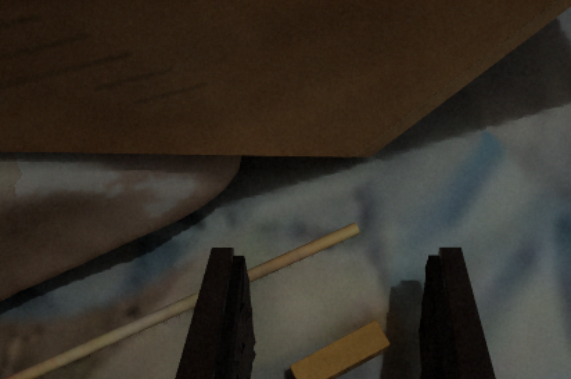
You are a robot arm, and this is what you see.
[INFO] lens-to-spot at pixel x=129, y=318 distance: 16.7cm.
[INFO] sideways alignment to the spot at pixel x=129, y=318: Left 4.4cm.
